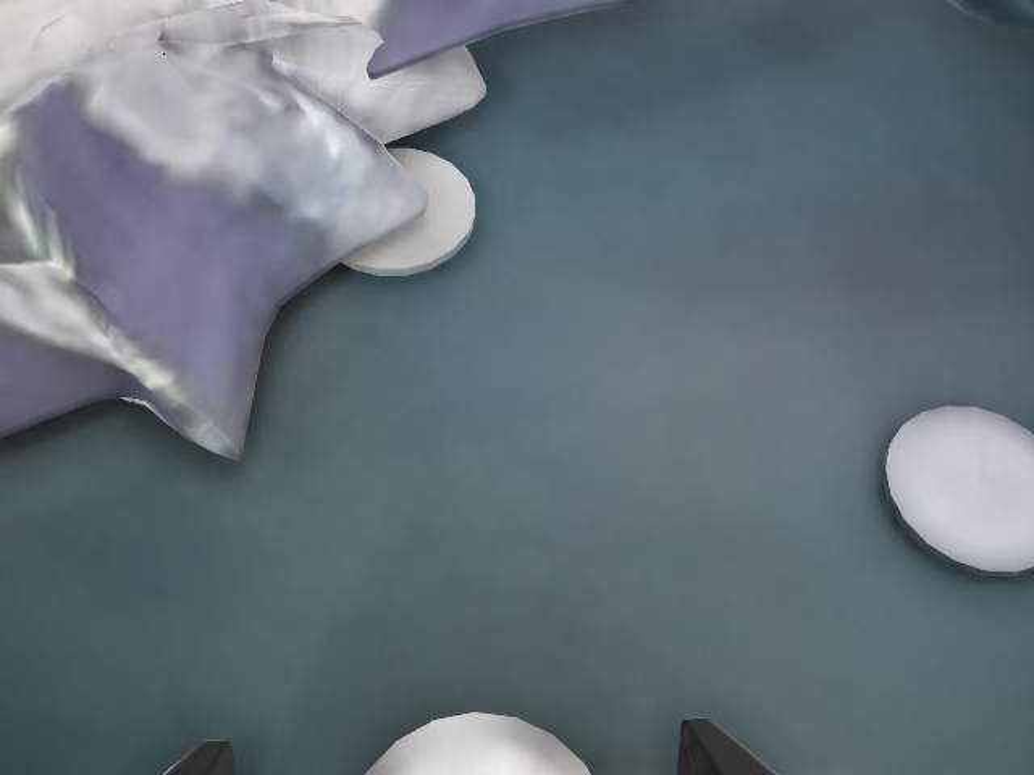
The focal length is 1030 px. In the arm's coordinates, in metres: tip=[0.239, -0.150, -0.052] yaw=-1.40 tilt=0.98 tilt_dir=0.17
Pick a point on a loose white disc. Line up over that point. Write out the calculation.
Loose white disc: pixel (957, 477)
Spot straight below the gripper: below the image
Error right in the image ≈ 0.071 m
Error up in the image ≈ 0.041 m
Image right, in the arm's axes = (cos(yaw), sin(yaw)) = (cos(-1.40), sin(-1.40)) = (0.170, -0.985)
Image up, in the arm's axes = (-sin(yaw), cos(yaw)) = (0.985, 0.170)
Move = error right * image right + error up * image up = 0.071 * (0.170, -0.985) + 0.041 * (0.985, 0.170) = (0.052, -0.063) m
Goal = tip + move = (0.239, -0.150) + (0.052, -0.063) = (0.291, -0.213) m
Length of the move = sqrt(0.052^2 + (-0.063)^2) = 0.082 m
Lined up to begin with (within 0.02 m)? 0.082 >= 0.02, so no
